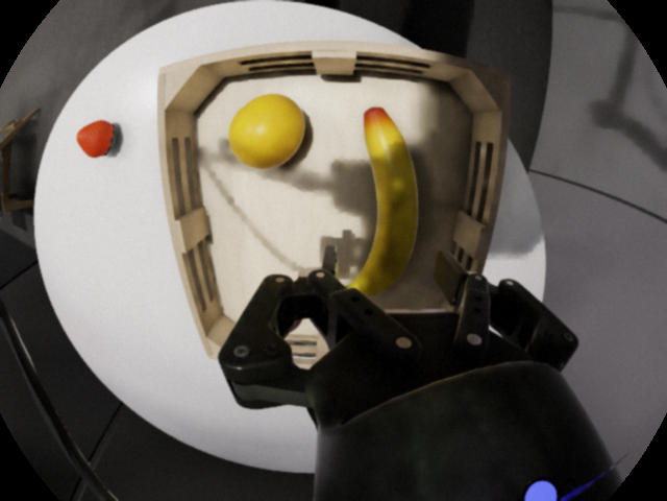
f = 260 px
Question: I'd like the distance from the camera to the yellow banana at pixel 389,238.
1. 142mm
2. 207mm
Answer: 2. 207mm

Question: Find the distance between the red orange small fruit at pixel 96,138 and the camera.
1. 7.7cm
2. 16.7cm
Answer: 2. 16.7cm

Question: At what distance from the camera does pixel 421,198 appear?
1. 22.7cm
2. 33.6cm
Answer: 1. 22.7cm

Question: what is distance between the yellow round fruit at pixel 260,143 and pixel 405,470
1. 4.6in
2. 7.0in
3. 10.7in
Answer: 2. 7.0in

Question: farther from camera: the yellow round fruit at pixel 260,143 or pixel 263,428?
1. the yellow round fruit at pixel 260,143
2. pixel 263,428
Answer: 2. pixel 263,428

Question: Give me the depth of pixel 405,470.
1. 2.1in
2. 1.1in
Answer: 2. 1.1in

